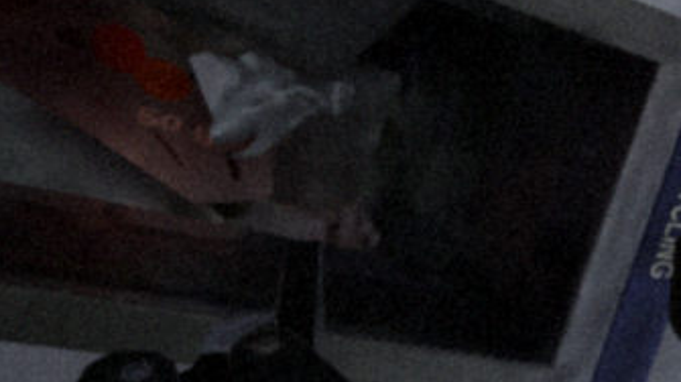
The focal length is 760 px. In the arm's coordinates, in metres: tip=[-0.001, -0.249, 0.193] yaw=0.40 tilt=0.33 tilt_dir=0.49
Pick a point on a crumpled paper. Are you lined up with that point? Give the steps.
Crumpled paper: pixel (234, 86)
Spot straight below the gripper: (284, 91)
Error right in the picture ≈ -0.015 m
Error up in the picture ≈ -0.005 m
Picture right, in the arm's axes = (cos(yaw), sin(yaw)) = (cos(0.40), sin(0.40)) = (0.921, 0.389)
Picture up, in the arm's axes = (-sin(yaw), cos(yaw)) = (-0.389, 0.921)
Move = error right × picture right + error up × picture up = -0.015 × (0.921, 0.389) + (-0.005) × (-0.389, 0.921) = (-0.012, -0.010) m
New position = tip + move = (-0.001, -0.249) + (-0.012, -0.010) = (-0.013, -0.259) m
Distance to move = √((-0.012)² + (-0.010)²) = 0.016 m
Lined up (within 0.02 m)? 0.016 < 0.02, so yes
